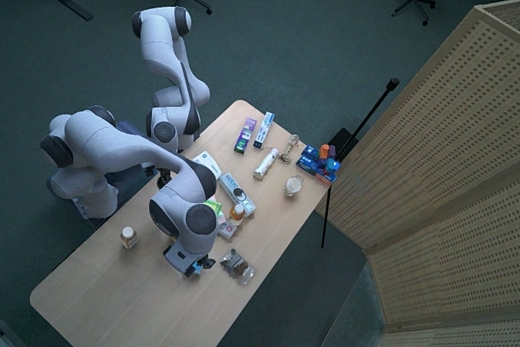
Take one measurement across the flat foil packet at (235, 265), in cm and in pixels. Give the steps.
Physical size ~ 14.4 cm
Edges: (225, 255), (249, 278)
Size in pixels = sqrt((249 - 225)**2 + (278 - 255)**2) = 33 px
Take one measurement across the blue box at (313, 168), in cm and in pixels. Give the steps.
Physical size ~ 20.6 cm
Edges: (299, 159), (333, 181)
Size in pixels = sqrt((333 - 299)**2 + (181 - 159)**2) = 40 px
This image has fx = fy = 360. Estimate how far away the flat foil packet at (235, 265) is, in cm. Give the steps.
Distance from the camera = focal length * physical size / size in pixels = 360 * 14.4 / 33 = 157.1 cm
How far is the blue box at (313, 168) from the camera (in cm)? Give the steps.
Distance from the camera = focal length * physical size / size in pixels = 360 * 20.6 / 40 = 185.4 cm
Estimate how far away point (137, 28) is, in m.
1.284
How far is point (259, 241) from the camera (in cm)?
165.8
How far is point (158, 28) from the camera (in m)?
1.198
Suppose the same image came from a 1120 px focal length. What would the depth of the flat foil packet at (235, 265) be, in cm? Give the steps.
Distance from the camera = focal length * physical size / size in pixels = 1120 * 14.4 / 33 = 488.7 cm
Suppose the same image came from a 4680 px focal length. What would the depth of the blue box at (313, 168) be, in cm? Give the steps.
Distance from the camera = focal length * physical size / size in pixels = 4680 * 20.6 / 40 = 2410.2 cm
